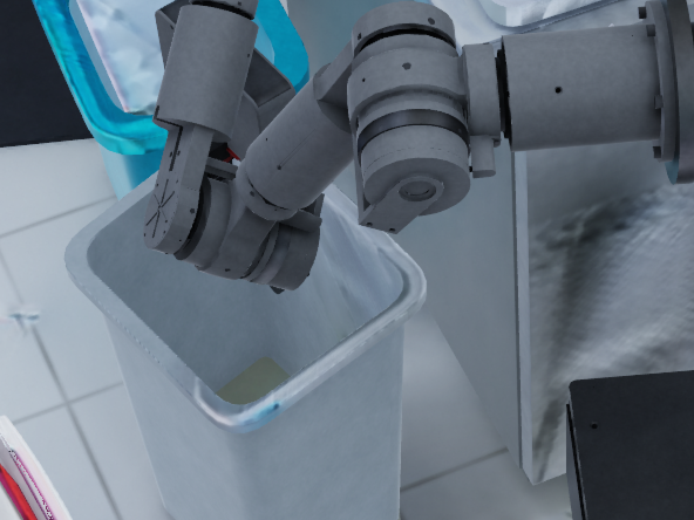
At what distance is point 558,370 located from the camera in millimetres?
2749

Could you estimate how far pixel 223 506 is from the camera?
9.101 ft

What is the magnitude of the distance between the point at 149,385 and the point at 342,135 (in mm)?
728

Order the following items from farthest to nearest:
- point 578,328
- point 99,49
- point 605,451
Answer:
point 99,49
point 578,328
point 605,451

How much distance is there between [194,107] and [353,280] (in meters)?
0.567

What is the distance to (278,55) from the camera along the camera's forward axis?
9.490 feet

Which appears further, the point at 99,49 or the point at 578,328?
the point at 99,49

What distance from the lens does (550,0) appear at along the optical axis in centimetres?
227.6

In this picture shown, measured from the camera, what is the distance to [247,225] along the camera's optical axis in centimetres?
221.1

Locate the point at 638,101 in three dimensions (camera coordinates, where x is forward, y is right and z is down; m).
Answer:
(1.962, 0.227, -0.124)

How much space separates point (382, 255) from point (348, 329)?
7.12 inches

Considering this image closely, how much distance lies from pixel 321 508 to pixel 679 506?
1.506 ft

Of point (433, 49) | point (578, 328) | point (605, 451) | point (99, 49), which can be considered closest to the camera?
point (433, 49)

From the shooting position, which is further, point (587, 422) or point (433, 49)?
point (587, 422)

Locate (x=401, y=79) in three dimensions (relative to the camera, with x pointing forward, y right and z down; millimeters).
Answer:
(1961, 42, -141)

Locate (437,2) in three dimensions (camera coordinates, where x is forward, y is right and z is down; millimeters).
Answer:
(2322, 84, -237)

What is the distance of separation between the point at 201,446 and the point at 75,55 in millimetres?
511

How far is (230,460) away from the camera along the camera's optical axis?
264.1 cm

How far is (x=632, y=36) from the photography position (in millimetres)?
1974

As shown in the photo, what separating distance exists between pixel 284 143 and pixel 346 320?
70.5 cm

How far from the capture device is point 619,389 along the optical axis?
2.581 metres

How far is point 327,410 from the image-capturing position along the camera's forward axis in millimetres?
2648
